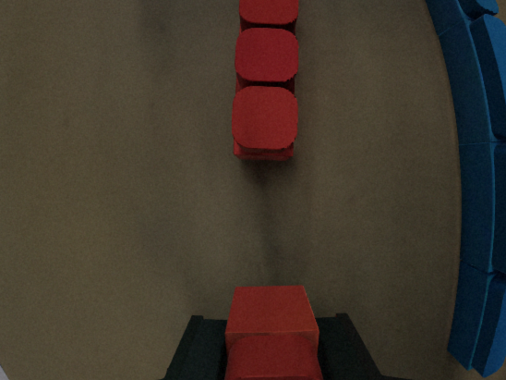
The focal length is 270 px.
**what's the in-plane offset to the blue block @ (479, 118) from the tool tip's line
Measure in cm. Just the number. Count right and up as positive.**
15.3, 11.6

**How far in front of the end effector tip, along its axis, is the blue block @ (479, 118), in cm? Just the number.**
5.2

